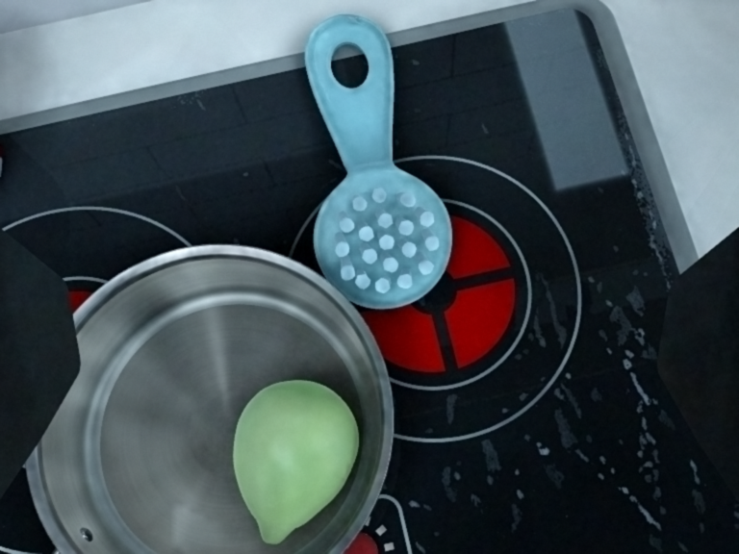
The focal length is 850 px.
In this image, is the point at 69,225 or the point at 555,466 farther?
the point at 69,225

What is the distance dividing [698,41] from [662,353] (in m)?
0.220

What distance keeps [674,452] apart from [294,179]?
142mm

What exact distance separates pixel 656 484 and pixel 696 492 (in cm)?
1.1

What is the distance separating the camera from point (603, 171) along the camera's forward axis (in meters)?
0.269

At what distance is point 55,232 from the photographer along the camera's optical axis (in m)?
0.275

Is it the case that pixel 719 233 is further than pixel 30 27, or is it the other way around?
pixel 30 27

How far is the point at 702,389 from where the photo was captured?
3.39 inches

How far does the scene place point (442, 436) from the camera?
24.9 cm

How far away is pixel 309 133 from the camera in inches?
11.01

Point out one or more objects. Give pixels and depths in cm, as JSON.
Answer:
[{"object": "light blue utensil", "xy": [358, 248], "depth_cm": 25.2}, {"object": "green fruit", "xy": [291, 422], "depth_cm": 21.9}]

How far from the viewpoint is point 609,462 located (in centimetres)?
24.4

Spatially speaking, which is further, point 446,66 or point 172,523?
point 446,66

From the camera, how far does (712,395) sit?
3.31 inches

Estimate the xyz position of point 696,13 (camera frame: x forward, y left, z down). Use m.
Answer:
(0.288, -0.111, -0.089)

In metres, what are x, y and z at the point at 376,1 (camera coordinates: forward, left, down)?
(0.297, -0.003, -0.096)

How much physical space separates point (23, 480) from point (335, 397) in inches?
3.94

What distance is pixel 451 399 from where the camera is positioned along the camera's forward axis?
25.2 cm
